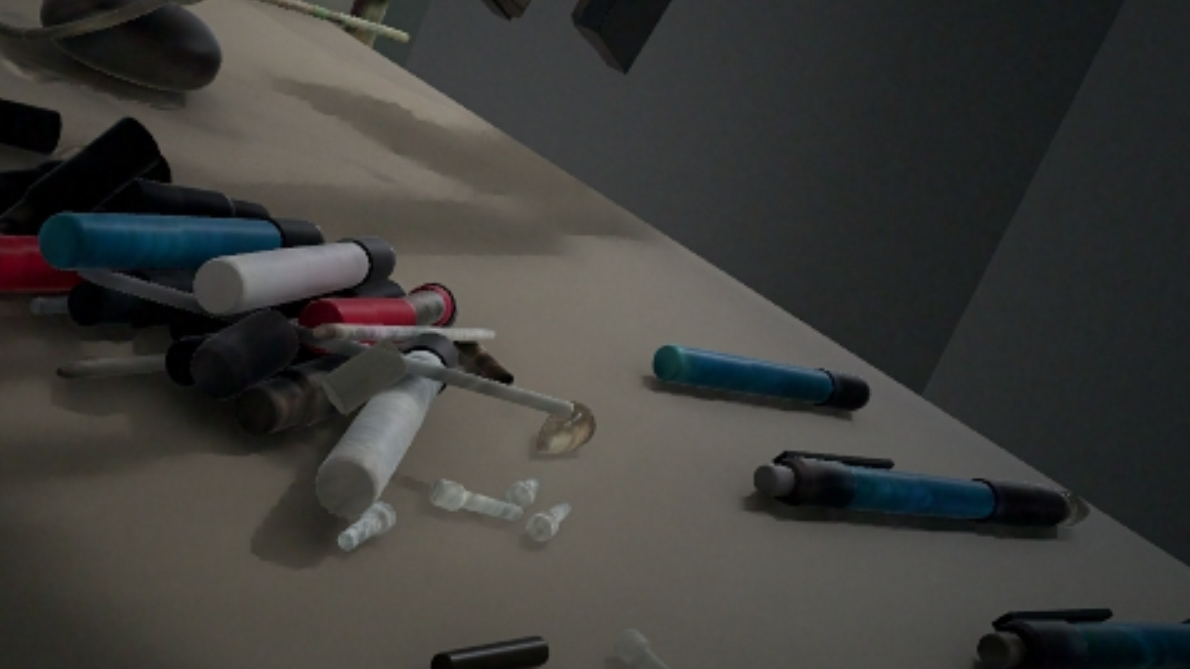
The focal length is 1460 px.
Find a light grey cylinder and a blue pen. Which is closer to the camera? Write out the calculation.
Light grey cylinder: at (349, 479), depth ≈ 22.0 cm
Blue pen: at (830, 487), depth ≈ 32.6 cm
Depths: 22.0 < 32.6
Closer to the camera: light grey cylinder
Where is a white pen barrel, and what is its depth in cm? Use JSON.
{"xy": [359, 261], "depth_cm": 30.4}
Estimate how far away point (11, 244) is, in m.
0.262
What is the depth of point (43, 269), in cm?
26.6
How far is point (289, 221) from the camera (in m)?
0.314
